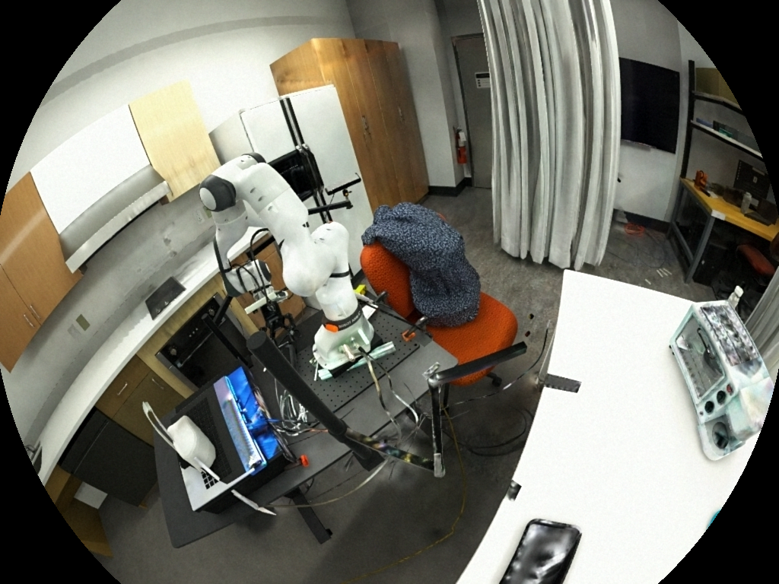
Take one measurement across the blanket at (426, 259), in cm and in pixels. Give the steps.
Physical span: about 66.5 cm
Edge pixels: (383, 205), (474, 317)
Apparent span = sqrt((474 - 383)^2 + (317 - 205)^2) = 144 px
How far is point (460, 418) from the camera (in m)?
1.37
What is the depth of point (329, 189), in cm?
114.7
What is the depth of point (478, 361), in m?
0.52
